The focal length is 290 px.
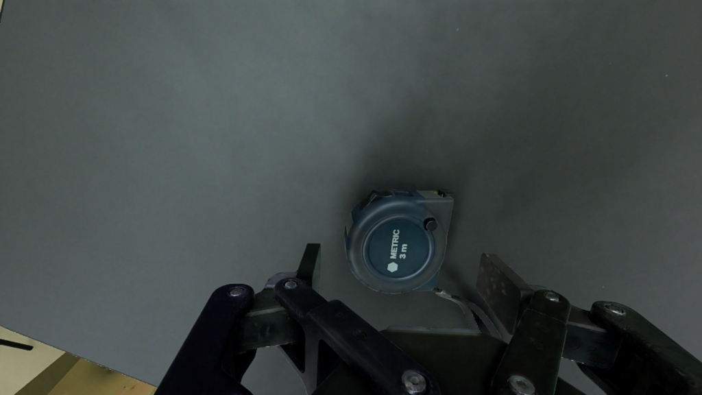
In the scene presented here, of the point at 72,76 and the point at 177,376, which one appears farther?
the point at 72,76

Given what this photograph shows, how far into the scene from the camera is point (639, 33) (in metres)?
0.166

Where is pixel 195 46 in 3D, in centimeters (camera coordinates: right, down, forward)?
(-9.0, -8.6, 16.6)

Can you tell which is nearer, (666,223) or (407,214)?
(407,214)

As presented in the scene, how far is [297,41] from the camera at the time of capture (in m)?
0.166

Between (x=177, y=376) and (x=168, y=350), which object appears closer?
(x=177, y=376)

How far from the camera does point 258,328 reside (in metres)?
0.102

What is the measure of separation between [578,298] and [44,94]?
377 millimetres

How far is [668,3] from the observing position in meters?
0.162

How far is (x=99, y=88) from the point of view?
17.1 cm

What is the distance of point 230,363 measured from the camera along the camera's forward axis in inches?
3.31

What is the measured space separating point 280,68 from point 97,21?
0.339 feet

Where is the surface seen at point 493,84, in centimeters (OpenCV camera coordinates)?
(8.6, -6.7, 17.3)

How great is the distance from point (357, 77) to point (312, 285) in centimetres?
12.1

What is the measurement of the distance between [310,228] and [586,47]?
0.653 ft

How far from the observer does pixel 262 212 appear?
0.631 ft

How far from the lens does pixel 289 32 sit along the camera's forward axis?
0.539 ft
